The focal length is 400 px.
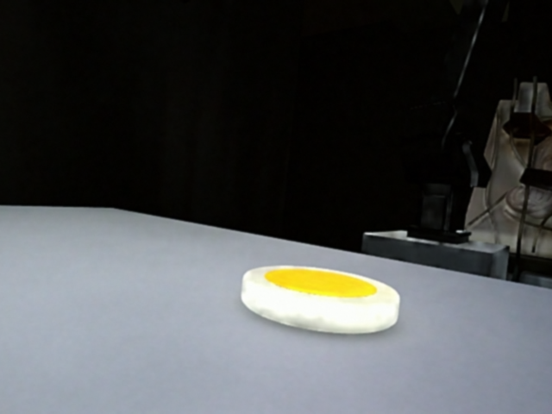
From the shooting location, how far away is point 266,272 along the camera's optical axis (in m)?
0.155

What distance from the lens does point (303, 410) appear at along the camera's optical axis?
0.076 metres

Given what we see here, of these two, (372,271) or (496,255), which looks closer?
(372,271)

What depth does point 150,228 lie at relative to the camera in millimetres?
328

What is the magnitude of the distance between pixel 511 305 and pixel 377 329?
93 mm

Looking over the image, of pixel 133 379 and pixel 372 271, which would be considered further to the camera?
pixel 372 271

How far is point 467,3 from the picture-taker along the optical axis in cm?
52.1

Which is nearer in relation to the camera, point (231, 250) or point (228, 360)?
point (228, 360)

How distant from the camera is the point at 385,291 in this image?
14.3 cm

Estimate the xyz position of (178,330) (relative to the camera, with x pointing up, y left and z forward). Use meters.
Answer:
(-0.034, 0.027, 0.109)

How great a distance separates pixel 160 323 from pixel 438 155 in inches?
16.81

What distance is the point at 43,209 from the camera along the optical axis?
1.296 ft

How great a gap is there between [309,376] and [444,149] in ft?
1.397

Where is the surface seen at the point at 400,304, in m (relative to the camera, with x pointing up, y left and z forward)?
(-0.040, -0.051, 0.165)

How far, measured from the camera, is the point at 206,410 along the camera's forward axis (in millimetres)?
72

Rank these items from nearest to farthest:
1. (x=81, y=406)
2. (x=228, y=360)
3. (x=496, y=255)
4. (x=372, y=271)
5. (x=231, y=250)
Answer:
(x=81, y=406) < (x=228, y=360) < (x=372, y=271) < (x=231, y=250) < (x=496, y=255)

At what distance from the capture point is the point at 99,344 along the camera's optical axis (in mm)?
94

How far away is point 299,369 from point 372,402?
0.018 metres

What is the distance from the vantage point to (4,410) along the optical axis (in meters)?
0.065

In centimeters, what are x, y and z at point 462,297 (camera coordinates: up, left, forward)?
(-4.2, -8.6, 18.8)

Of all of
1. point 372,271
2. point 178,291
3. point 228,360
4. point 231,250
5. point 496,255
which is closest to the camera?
point 228,360

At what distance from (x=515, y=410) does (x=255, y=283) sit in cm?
7.7

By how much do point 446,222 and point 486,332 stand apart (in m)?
0.367
